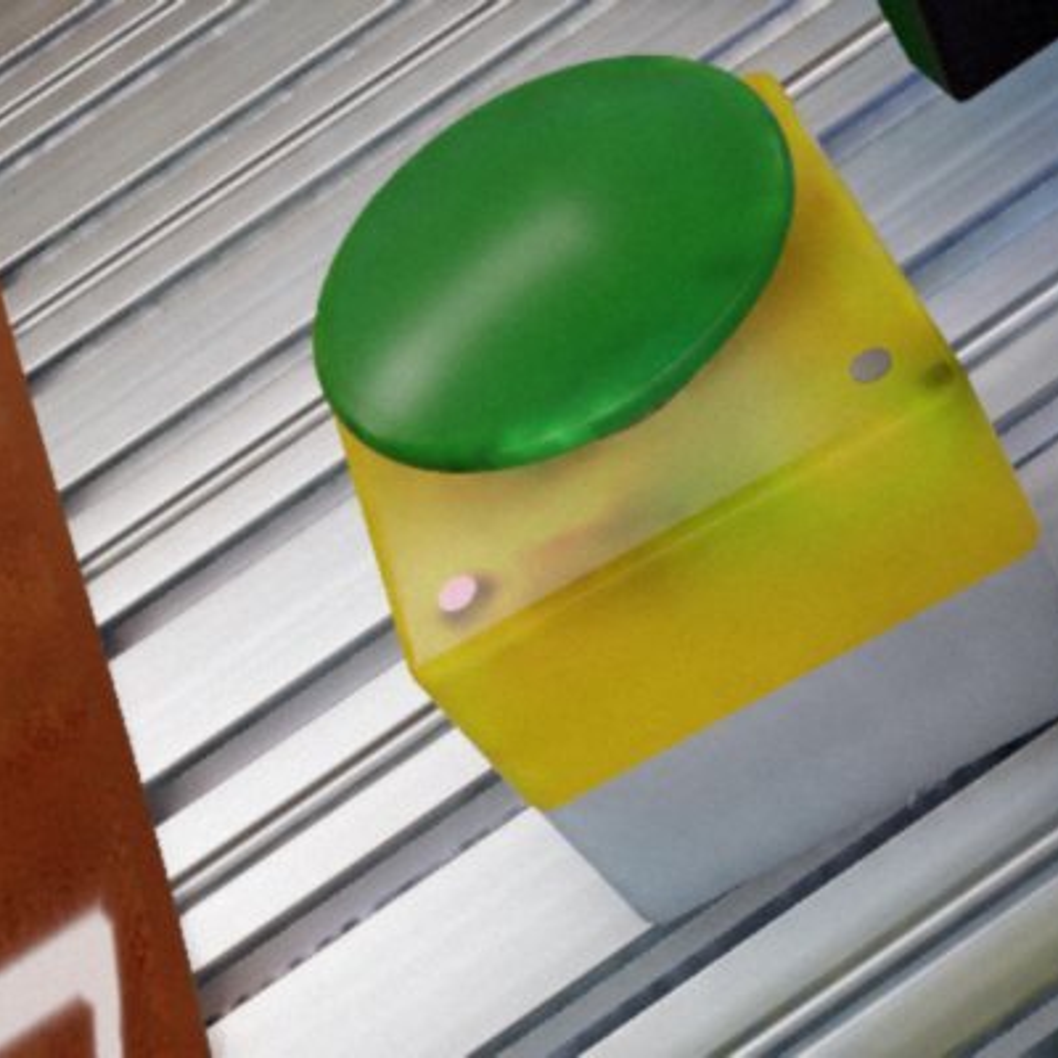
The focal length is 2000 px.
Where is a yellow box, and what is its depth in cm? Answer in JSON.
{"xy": [678, 419], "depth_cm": 23.2}
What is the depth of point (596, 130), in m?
0.232
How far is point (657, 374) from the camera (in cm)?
21.0
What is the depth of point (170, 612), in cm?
35.9
